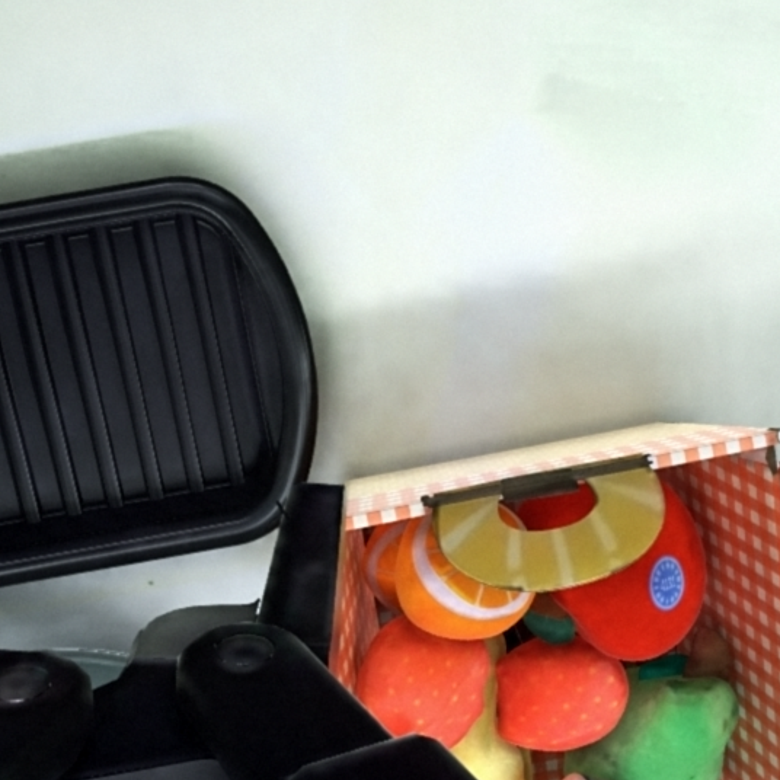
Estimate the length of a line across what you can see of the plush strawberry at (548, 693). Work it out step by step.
Physical size ≈ 5.4 cm
Edges: (496, 695), (628, 690)
Size in the image = √((628 − 496)² + (695 − 690)²) = 132 px
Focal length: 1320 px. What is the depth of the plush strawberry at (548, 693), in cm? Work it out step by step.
Distance = focal length × physical size / size in the image = 1320 × 5.4 / 132 = 54.0 cm
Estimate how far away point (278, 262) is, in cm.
51.4
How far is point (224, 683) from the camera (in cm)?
11.0
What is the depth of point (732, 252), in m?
0.560
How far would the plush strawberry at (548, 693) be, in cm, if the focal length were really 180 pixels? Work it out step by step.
Distance = focal length × physical size / size in the image = 180 × 5.4 / 132 = 7.4 cm
